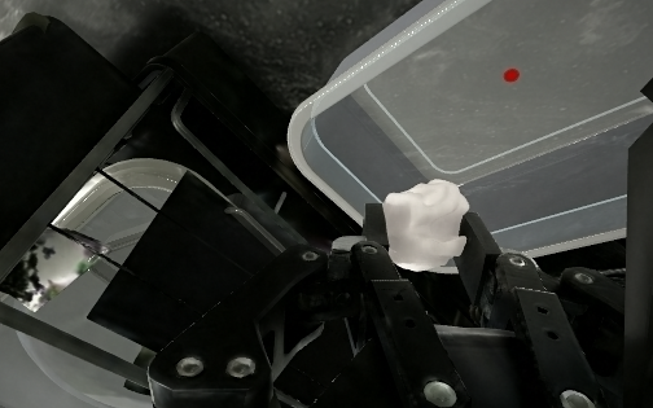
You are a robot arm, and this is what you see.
Query: Out of the spot at (43, 31) and the white crumpled scrap near (411, 226), which one is the farther away?
Result: spot at (43, 31)
Query: Between the spot at (204, 246) and the spot at (62, 158), which is further from where the shot was taken?
Result: spot at (204, 246)
Query: Are the camera and the spot at (477, 360) separated by more than 6 inches? (Y/N)
Result: N.
Query: So how far away from us is the spot at (255, 172) in this picture, in inches? Leave out the unit.
Result: 11.6
Query: Let me check the distance from the spot at (477, 360) to the white crumpled scrap near (411, 226). (in inches) Leave out the unit.
Result: 2.7
Query: What is the distance between the camera and the spot at (261, 196), in inches? Leave out the unit.
Result: 12.3
